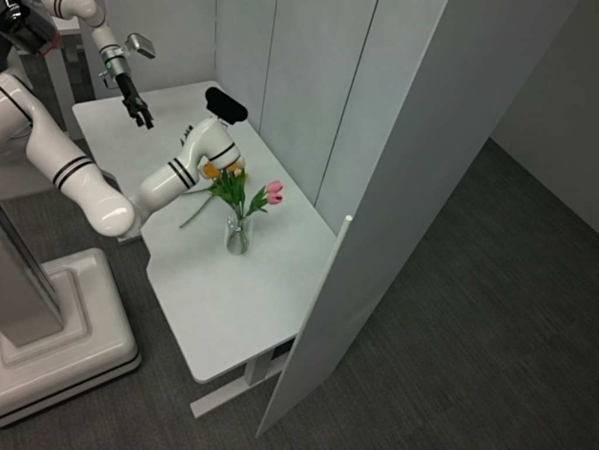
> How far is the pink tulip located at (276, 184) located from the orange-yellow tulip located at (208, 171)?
0.18 m.
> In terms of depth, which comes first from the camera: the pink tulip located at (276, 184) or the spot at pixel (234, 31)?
The pink tulip located at (276, 184).
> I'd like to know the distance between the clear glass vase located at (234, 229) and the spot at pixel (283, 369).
0.41 m.
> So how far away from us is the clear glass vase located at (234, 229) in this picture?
1.21 m.
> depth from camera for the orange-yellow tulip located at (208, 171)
1.12 m.
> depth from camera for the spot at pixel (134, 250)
2.11 m.
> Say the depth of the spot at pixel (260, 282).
1.27 m.
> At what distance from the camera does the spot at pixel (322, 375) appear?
1.69 m.
